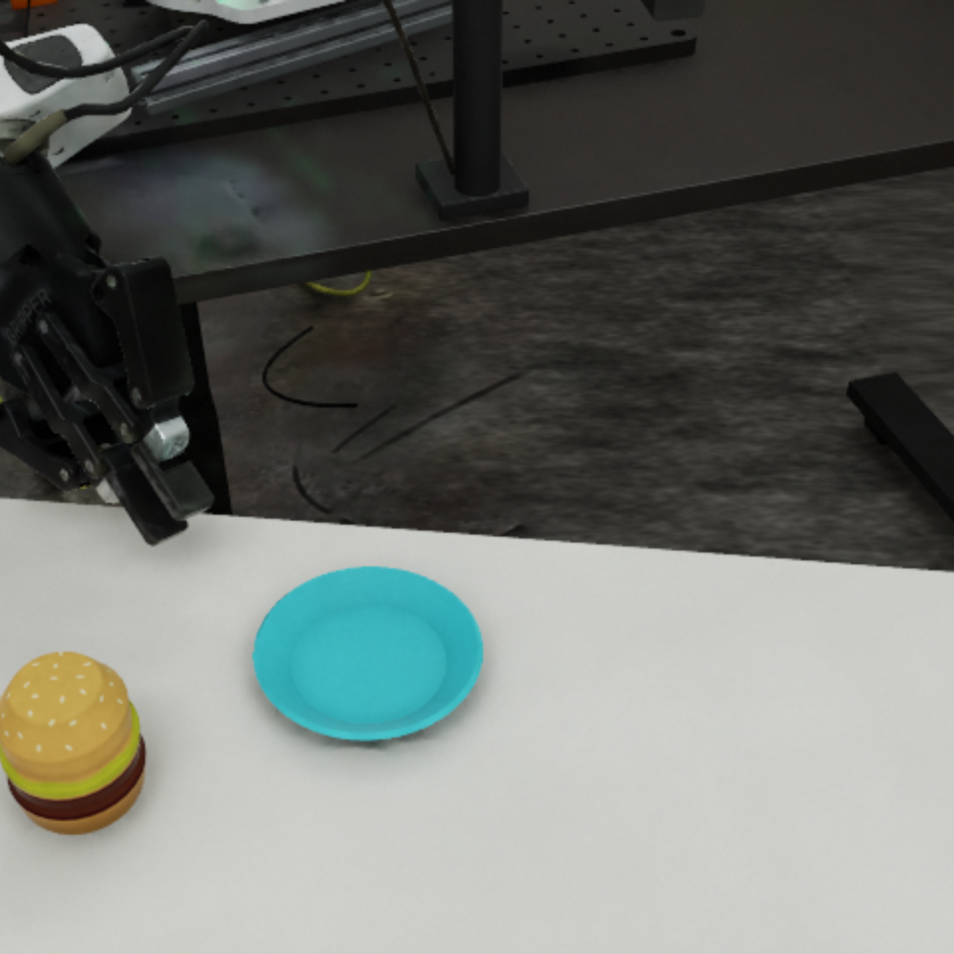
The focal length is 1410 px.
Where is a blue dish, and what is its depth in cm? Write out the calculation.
Pixel: (364, 621)
Edge pixels: (252, 652), (482, 652)
Apparent size = 482 - 252 = 230 px
Actual size ≈ 9.5 cm
Depth = focal length · actual size / apparent size = 1410 · 9.5 / 230 = 58.2 cm
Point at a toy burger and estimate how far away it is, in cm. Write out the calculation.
Pixel: (84, 782)
Edge pixels: (41, 656), (99, 828)
Apparent size = √((99 - 41)² + (828 - 656)²) = 182 px
Actual size ≈ 6.9 cm
Depth = focal length · actual size / apparent size = 1410 · 6.9 / 182 = 53.5 cm
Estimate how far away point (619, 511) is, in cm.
183.8
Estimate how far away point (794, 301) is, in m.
2.175
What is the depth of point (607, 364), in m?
2.078
